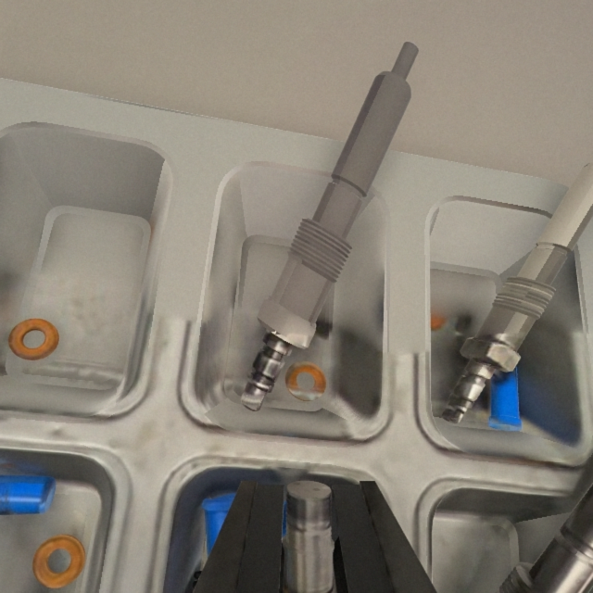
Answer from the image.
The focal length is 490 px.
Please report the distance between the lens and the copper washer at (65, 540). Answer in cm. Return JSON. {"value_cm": 16.2}
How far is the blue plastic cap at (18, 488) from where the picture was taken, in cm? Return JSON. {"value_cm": 15.6}
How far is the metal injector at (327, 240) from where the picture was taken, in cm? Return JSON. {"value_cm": 16.8}
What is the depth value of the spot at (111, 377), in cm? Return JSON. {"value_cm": 18.3}
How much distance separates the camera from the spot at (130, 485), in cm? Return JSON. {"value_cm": 14.1}
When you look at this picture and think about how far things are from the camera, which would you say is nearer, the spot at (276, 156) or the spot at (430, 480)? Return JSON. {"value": "spot at (430, 480)"}
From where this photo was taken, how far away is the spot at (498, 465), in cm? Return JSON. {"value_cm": 16.3}
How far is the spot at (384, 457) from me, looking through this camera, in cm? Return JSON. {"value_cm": 15.7}
